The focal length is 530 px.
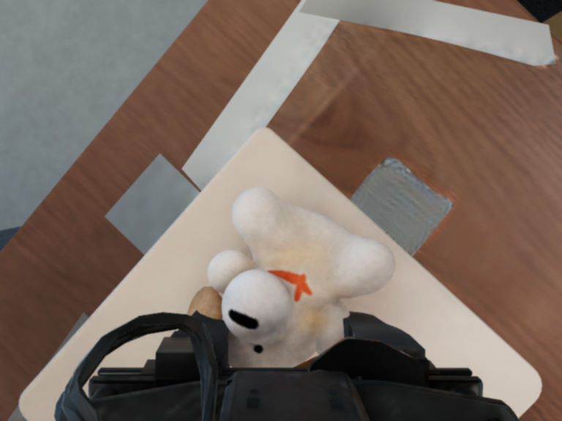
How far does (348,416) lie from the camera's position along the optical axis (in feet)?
0.318

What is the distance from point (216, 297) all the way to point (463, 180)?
186mm

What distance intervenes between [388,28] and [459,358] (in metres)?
0.184

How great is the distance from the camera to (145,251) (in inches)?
12.01

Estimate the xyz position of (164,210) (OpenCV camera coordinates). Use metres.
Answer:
(-0.067, 0.000, 0.303)

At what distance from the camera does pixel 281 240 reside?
0.160 metres

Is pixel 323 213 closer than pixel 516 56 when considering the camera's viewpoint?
Yes

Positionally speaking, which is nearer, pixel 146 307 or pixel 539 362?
pixel 146 307

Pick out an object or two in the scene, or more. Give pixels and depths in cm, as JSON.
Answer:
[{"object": "puppy doll", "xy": [294, 262], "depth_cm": 16.1}]

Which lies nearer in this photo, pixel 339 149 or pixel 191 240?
pixel 191 240

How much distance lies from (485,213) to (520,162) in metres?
0.035

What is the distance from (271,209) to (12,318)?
0.229 m

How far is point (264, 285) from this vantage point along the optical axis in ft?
0.495

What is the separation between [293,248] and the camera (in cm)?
16.1

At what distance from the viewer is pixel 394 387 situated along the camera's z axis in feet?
0.381

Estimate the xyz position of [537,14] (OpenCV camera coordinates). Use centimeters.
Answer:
(38.6, -29.5, 79.2)

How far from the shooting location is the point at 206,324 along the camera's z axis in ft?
0.525

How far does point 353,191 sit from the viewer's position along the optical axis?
302 mm
